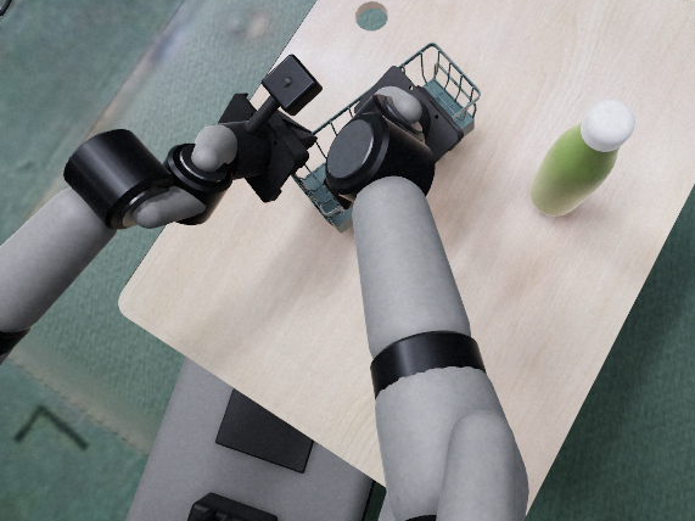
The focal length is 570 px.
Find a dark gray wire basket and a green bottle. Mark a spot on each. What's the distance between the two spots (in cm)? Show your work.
Dark gray wire basket: at (450, 104), depth ≈ 73.4 cm
Green bottle: at (554, 177), depth ≈ 62.9 cm
Difference across the image ≈ 14.4 cm
Depth difference = 73.4 - 62.9 = 10.5 cm
Distance = √(difference across the image² + depth difference²) = √(14.4² + 10.5²) = 17.8 cm
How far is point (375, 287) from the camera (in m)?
0.336
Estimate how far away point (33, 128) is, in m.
1.606
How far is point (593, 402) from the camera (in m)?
1.357
